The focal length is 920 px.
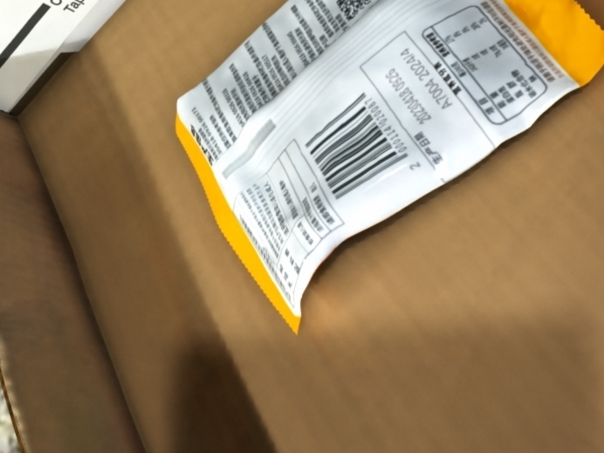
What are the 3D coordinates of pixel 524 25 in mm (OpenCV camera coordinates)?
(55, -49, 228)

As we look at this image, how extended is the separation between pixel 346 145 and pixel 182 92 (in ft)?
0.286

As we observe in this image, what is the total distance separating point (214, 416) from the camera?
0.827 ft

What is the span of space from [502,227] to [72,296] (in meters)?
0.141

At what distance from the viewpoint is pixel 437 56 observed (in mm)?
228

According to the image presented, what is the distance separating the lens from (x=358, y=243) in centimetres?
24.3

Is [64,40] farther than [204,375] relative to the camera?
Yes

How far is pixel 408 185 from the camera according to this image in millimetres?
220

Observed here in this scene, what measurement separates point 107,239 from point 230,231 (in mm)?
61

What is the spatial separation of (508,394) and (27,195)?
0.598ft

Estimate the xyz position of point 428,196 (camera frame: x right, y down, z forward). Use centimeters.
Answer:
(3.2, -0.8, 23.5)

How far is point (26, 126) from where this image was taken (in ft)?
1.129

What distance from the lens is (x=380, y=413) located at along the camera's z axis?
223 mm

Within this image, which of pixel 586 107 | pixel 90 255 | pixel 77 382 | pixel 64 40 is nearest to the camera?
pixel 586 107

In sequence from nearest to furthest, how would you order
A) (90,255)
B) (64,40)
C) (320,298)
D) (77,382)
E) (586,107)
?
(586,107) → (320,298) → (77,382) → (90,255) → (64,40)

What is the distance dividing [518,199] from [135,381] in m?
0.126

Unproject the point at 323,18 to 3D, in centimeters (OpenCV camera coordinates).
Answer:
(0.6, -5.7, 25.5)

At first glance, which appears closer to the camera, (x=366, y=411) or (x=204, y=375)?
(x=366, y=411)

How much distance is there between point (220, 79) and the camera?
272mm

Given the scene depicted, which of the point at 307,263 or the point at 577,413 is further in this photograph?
the point at 307,263

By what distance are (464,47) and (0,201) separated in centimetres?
16.1

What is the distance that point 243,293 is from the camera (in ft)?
0.851

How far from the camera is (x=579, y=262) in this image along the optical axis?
0.207 m
